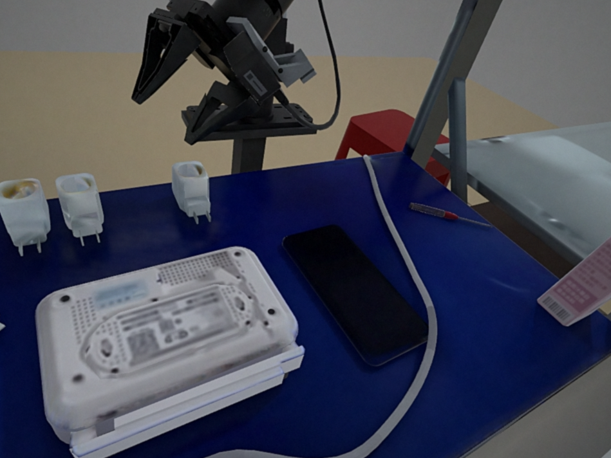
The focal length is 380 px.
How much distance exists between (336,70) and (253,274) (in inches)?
11.88

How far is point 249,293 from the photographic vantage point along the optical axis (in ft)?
1.071

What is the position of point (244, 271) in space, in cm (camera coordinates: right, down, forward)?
(-5.5, 3.8, 34.4)

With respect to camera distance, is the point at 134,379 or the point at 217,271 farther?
the point at 217,271

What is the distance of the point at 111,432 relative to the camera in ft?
0.754

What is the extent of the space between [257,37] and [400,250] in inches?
11.07

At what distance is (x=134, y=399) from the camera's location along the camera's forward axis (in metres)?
0.249

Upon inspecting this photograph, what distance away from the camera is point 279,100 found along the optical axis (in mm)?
348

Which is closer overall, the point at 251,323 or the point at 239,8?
the point at 251,323

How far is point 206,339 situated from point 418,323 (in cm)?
20.5

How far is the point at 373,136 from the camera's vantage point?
1.197m

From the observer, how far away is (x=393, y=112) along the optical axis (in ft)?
4.518

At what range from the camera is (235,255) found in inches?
14.05

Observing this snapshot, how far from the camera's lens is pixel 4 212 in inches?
13.40

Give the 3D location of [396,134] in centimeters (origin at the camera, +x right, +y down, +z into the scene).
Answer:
(29.5, -30.6, 124.0)

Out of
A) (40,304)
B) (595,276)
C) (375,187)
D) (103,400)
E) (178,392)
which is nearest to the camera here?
(103,400)

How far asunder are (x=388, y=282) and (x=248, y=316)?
16.8cm
